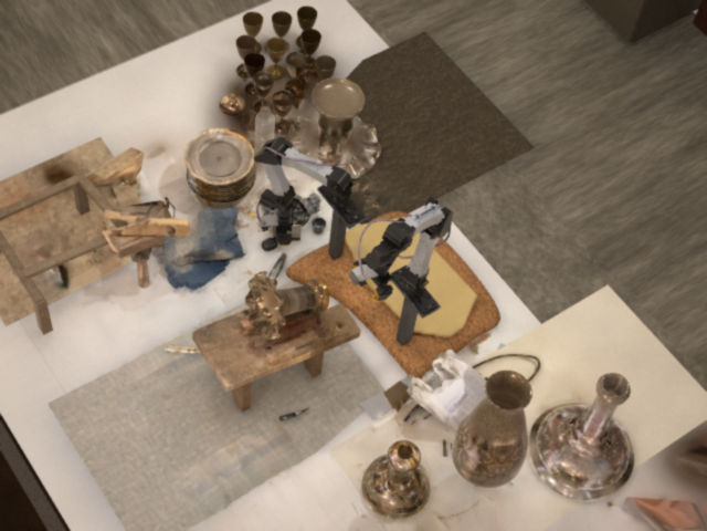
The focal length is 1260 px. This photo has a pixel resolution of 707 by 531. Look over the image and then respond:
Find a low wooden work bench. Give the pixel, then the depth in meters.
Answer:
(223,354), 4.423 meters

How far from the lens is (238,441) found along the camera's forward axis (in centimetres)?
454.9

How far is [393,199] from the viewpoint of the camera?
522.8 cm

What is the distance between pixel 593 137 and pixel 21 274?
250.8 cm

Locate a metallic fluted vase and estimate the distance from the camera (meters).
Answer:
(260, 302), 4.444 meters

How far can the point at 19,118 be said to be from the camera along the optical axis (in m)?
5.306

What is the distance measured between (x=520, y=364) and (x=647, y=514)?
74.3 centimetres

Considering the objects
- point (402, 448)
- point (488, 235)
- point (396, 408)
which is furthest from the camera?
point (488, 235)

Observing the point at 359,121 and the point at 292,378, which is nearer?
the point at 292,378

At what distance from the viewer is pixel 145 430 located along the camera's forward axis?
4.543 meters

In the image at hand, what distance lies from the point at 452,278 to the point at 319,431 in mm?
828

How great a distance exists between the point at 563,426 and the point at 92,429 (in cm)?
170.1

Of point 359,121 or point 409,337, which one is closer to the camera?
point 409,337

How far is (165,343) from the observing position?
4.753 meters

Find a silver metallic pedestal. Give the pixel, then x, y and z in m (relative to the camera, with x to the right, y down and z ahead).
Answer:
(580, 447), at (0.808, 0.647, 4.485)

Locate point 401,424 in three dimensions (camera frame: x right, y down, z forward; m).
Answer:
(0.177, 0.584, 4.646)

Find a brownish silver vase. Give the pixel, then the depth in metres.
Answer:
(491, 425), 4.090 metres

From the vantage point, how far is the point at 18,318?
4761mm

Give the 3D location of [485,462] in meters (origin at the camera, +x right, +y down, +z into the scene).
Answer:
(0.440, 0.657, 4.199)

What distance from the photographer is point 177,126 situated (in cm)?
535.3

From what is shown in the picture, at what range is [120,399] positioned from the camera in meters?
4.605

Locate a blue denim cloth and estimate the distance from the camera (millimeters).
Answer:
(218, 243), 4956 millimeters
